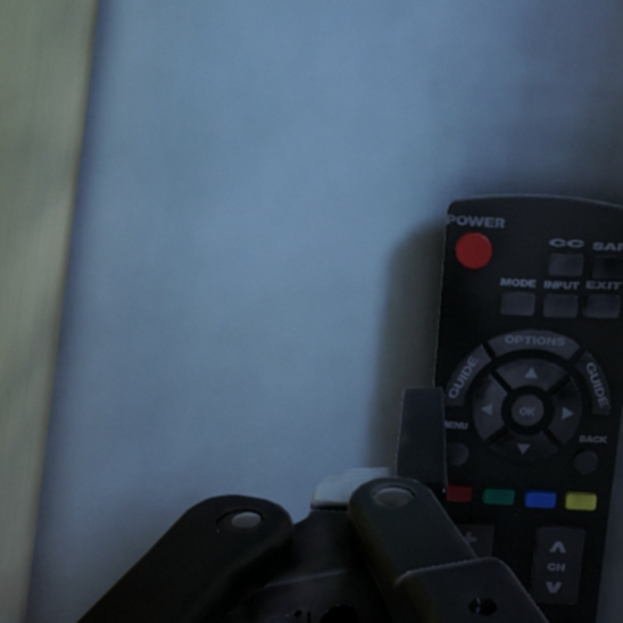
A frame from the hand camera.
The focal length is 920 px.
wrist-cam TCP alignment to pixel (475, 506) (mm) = 13 left / 43 down
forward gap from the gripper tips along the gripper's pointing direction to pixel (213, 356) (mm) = 78
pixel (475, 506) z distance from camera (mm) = 231
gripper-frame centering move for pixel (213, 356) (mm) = 83 left / 12 down
